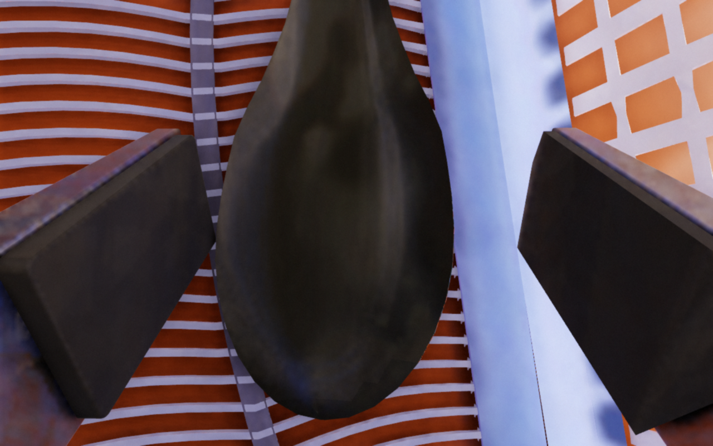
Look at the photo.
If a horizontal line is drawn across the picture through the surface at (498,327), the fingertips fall above it.
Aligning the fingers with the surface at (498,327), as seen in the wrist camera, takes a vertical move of 4.1 cm down.
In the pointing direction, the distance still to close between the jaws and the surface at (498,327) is 0.6 cm.
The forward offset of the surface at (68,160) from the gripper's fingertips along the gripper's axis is 0.9 cm.
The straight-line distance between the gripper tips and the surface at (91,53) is 6.8 cm.
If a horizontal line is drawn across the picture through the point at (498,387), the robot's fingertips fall above it.
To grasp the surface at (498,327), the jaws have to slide right.
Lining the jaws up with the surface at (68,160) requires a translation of 6.3 cm to the left and 0.3 cm up.
